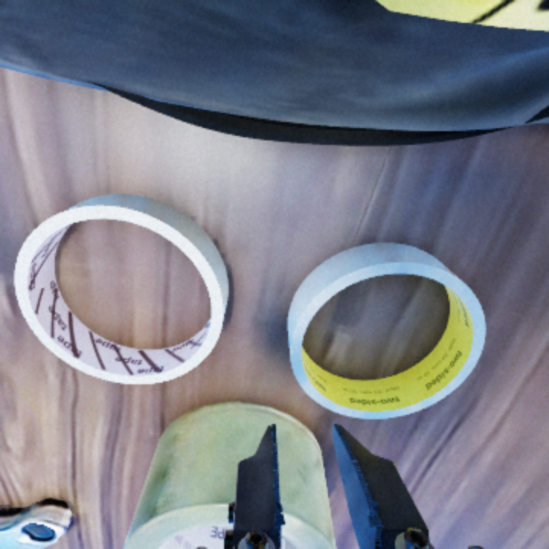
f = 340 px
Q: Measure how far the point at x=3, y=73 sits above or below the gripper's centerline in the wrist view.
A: 0.15 m up
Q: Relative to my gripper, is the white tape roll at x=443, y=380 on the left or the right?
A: right
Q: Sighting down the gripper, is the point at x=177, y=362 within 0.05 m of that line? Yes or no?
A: no
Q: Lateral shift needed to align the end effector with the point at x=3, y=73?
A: 0.12 m left
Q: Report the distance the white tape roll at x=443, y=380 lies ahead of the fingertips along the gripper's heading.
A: 0.03 m
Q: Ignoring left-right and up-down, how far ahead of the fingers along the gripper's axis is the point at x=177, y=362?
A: 0.04 m
